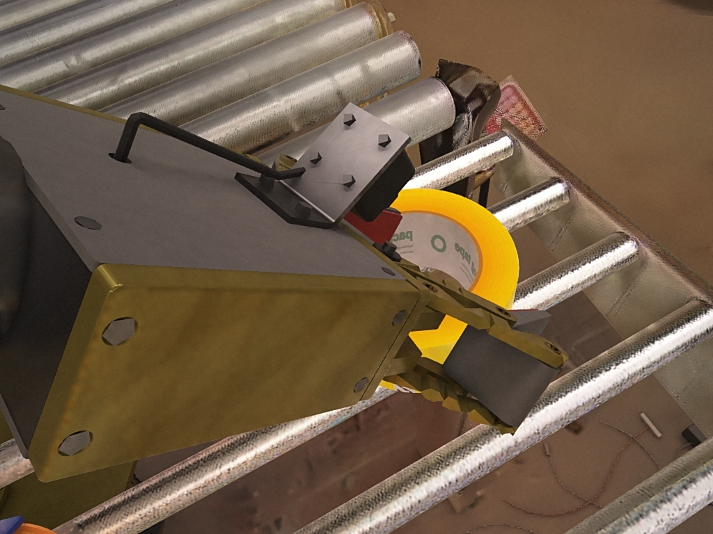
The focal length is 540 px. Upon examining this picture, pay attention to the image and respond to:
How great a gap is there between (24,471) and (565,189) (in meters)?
0.424

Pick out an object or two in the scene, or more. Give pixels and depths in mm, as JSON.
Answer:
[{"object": "metal roller", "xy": [401, 505], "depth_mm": 295}]

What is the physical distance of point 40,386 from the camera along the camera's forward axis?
0.090 metres

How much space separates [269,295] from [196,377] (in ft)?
0.067

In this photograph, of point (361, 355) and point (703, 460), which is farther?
point (703, 460)

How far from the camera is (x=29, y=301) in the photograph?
0.095 meters

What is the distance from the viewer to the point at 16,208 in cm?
9.4

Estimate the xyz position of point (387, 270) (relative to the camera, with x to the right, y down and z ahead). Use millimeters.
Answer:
(8, 1, 149)

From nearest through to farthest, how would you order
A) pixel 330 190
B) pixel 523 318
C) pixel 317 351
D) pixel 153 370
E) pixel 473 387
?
pixel 153 370 → pixel 317 351 → pixel 330 190 → pixel 473 387 → pixel 523 318

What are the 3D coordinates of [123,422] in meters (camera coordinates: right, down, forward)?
(-0.041, 0.027, 0.095)

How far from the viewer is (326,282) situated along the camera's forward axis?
119 mm

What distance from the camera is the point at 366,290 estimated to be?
127 millimetres

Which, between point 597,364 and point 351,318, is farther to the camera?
point 597,364

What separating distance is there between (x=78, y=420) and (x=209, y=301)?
28 millimetres

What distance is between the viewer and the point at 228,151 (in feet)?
0.479

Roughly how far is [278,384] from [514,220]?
329 millimetres

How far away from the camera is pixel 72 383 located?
84mm

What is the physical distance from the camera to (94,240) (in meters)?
0.087
